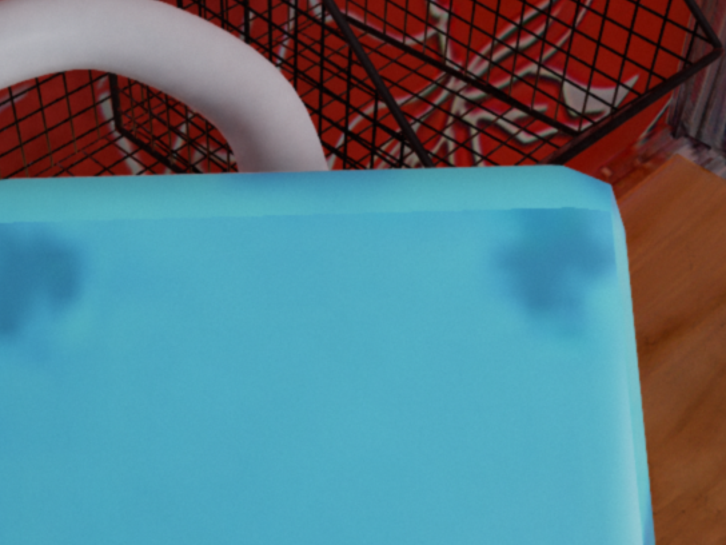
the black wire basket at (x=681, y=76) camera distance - 370 millimetres
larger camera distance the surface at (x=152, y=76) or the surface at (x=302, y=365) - the surface at (x=152, y=76)
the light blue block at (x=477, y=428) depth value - 84 millimetres
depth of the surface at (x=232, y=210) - 84 millimetres
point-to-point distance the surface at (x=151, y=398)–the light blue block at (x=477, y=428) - 22 millimetres
